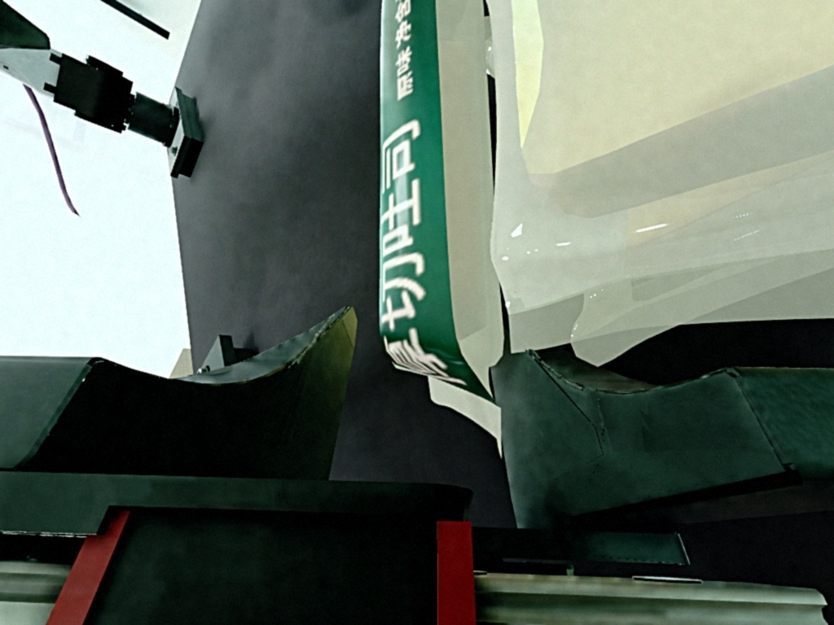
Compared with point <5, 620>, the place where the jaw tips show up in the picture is higher.
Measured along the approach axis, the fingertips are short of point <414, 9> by 0.035 m.
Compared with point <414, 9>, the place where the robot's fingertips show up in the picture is lower.
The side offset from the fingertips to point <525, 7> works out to 0.027 m to the right.
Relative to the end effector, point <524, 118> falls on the right.
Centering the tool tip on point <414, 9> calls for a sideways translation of 0.003 m to the left.
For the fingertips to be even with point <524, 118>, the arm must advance 0.007 m.
